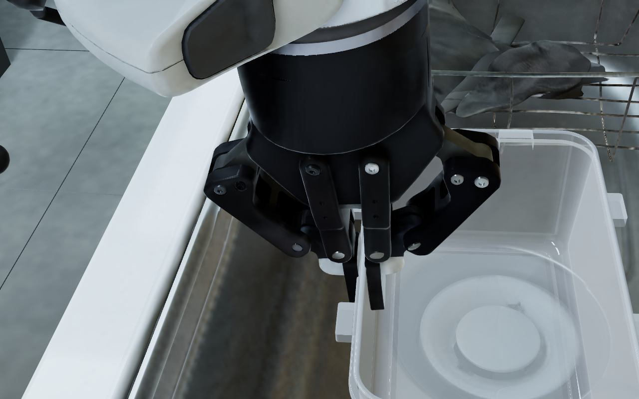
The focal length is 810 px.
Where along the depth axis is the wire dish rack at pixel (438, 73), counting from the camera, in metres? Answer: About 0.677 m.
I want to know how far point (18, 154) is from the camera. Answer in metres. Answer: About 2.018 m.
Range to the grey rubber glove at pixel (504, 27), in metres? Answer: About 0.884 m.
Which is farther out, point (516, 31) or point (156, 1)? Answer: Point (516, 31).
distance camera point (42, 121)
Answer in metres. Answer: About 2.115 m.
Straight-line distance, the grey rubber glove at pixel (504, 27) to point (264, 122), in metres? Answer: About 0.641 m.
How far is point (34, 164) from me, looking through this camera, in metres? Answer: About 1.986 m.
